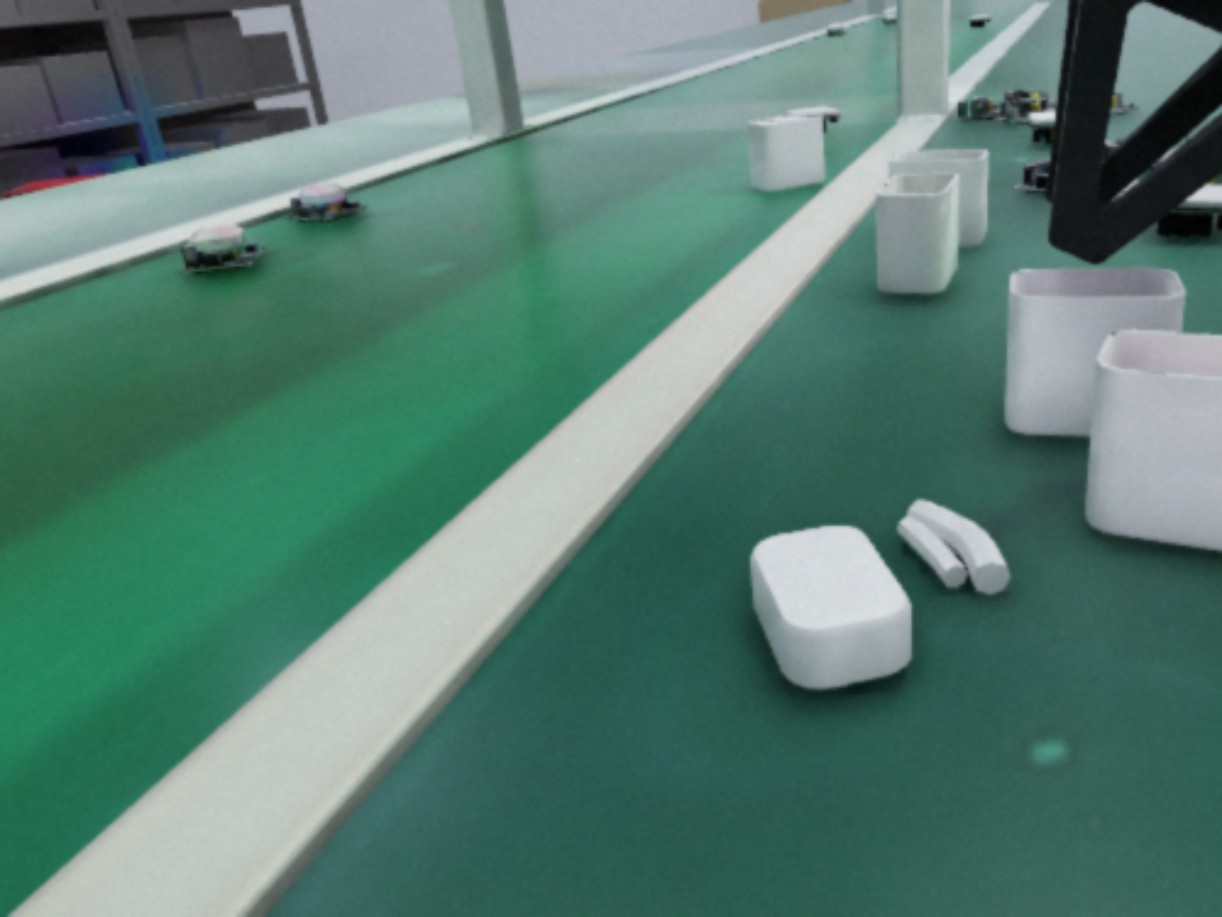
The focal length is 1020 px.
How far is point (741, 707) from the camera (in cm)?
19.7
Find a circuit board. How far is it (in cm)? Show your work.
Pixel: (211, 255)
Edges: (181, 249), (265, 249)
Size in the image = 265 - 181 = 84 px
Real size ≈ 4.8 cm
Depth = focal length * real size / size in the image = 1020 * 4.8 / 84 = 58.3 cm
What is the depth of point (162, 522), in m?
0.29
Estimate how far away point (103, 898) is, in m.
0.16
